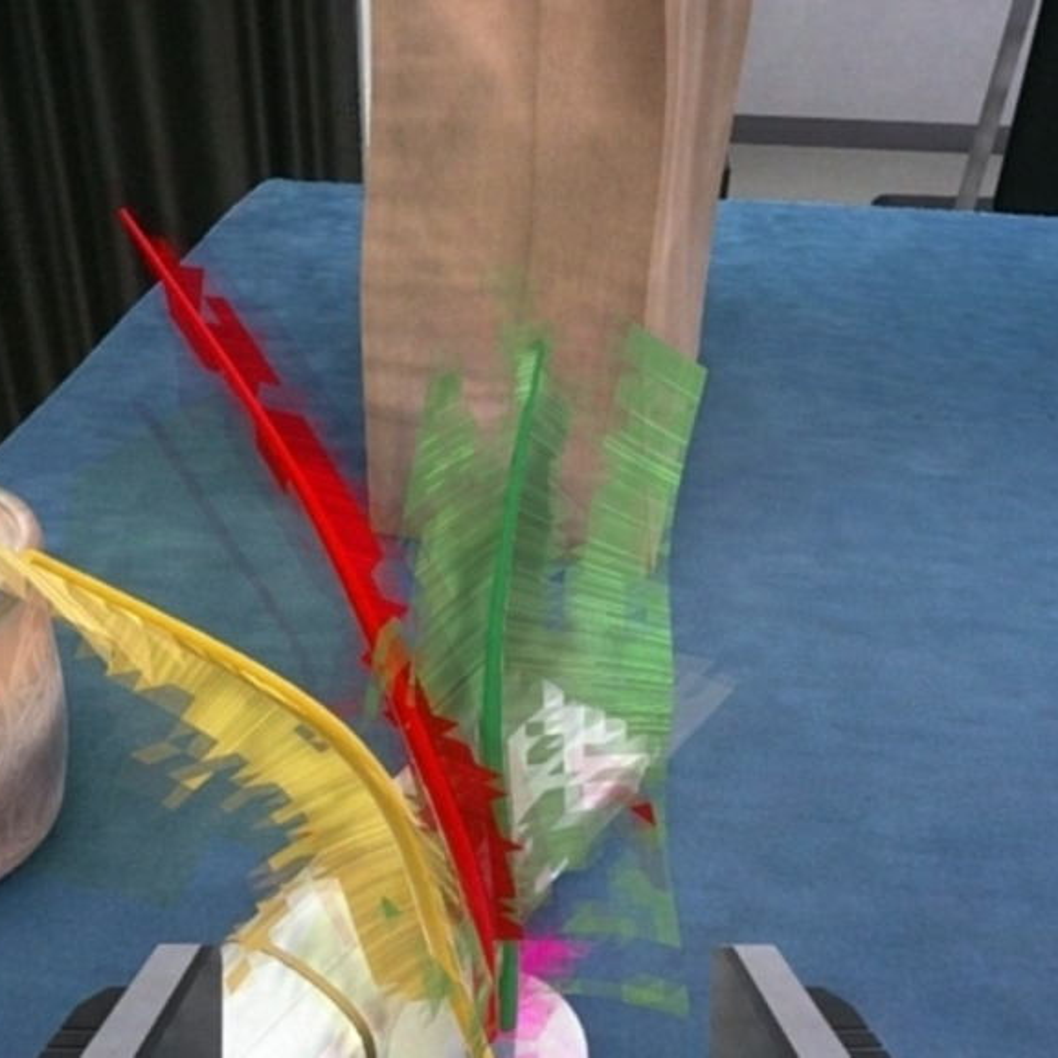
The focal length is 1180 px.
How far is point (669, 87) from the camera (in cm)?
34.8
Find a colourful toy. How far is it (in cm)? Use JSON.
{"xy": [270, 597], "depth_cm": 12.4}
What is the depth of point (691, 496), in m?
0.479
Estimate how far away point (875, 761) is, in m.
0.351
